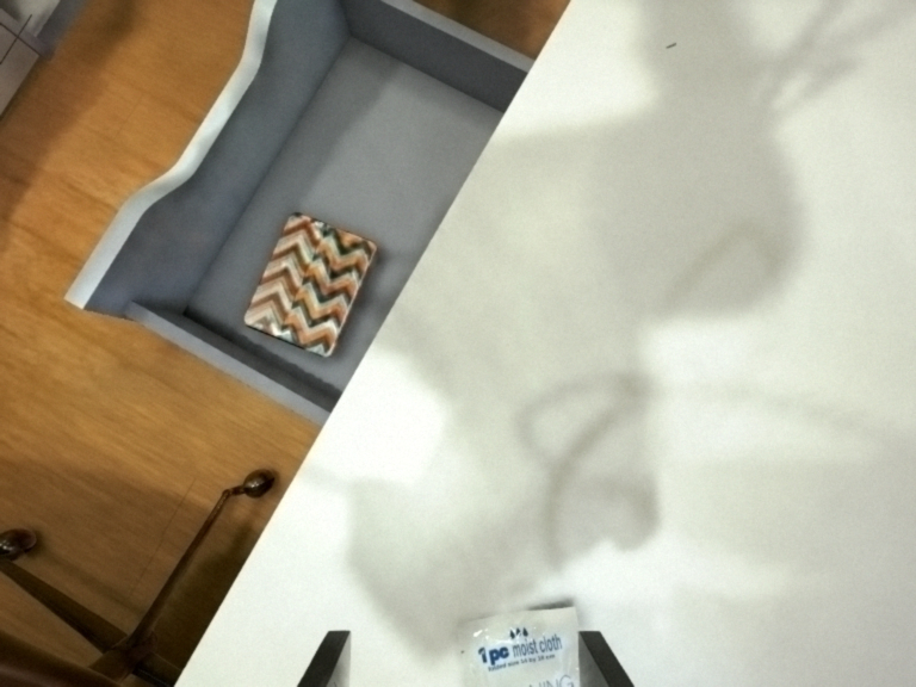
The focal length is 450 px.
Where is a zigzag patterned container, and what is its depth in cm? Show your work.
Pixel: (329, 280)
Endpoints: (287, 342), (336, 226)
Size in the image = √((336 − 287)² + (342 − 226)²) = 126 px
Physical size ≈ 10.4 cm
Depth = focal length × physical size / size in the image = 450 × 10.4 / 126 = 37.1 cm
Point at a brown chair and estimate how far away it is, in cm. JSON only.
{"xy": [119, 658], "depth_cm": 77.9}
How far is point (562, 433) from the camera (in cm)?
23.3
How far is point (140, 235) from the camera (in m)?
0.31
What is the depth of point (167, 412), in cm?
98.5
